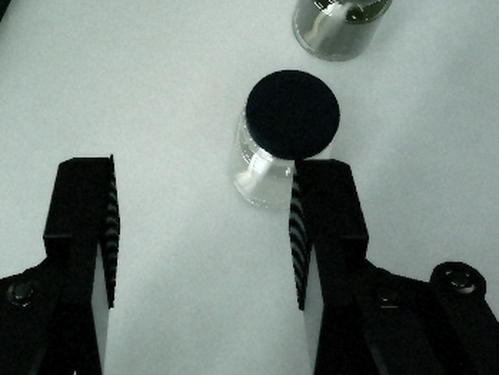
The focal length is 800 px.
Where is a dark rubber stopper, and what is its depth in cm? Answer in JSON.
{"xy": [296, 103], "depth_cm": 16.1}
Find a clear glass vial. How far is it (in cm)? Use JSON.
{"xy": [325, 33], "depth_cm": 19.1}
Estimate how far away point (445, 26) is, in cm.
20.8
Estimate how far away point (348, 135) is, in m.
0.195
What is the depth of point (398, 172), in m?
0.191
